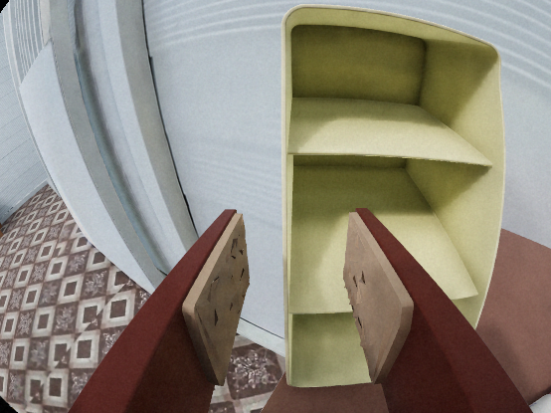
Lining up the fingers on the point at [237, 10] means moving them 0.069 metres left and 0.186 metres up.
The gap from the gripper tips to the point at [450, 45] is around 0.127 metres.
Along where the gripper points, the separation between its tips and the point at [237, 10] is 0.231 metres.
